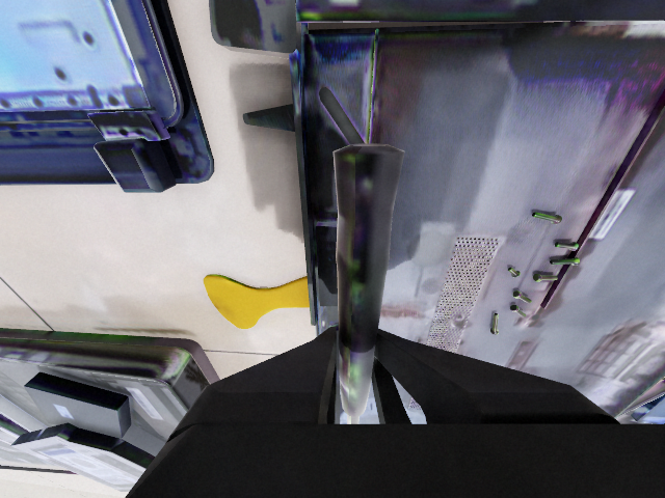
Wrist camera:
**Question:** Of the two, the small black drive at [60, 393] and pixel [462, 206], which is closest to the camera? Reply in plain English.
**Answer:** From the camera's viewpoint, the closer of the small black drive at [60, 393] and pixel [462, 206] is pixel [462, 206].

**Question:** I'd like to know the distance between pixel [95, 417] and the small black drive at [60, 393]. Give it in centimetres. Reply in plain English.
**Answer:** A string stretched from pixel [95, 417] to the small black drive at [60, 393] would measure 3.6 centimetres.

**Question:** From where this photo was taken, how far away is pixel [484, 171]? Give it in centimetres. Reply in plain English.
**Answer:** The z-distance from the camera to pixel [484, 171] is 10.0 centimetres.

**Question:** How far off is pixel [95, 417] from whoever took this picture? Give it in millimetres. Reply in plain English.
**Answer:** The distance from the camera to pixel [95, 417] is 199 millimetres.

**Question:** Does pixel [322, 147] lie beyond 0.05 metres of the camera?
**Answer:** yes

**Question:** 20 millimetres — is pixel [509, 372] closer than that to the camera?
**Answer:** no

